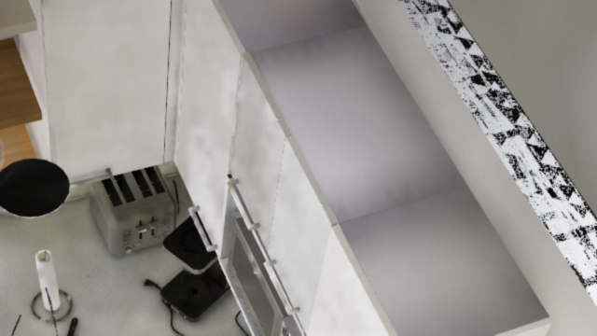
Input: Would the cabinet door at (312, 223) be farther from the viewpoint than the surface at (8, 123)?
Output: no
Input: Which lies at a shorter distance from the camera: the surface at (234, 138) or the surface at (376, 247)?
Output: the surface at (376, 247)
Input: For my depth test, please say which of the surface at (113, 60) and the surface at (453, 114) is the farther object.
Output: the surface at (113, 60)
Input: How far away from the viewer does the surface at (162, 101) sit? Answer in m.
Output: ~3.97 m
